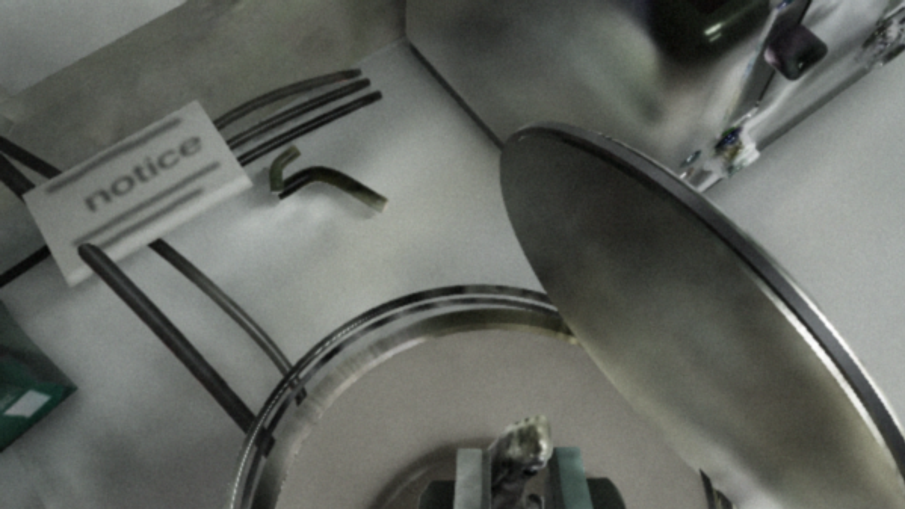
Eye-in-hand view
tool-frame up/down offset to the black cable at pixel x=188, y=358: 0.049 m down
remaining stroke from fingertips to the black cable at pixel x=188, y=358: 0.168 m
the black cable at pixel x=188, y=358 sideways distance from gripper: 0.130 m left
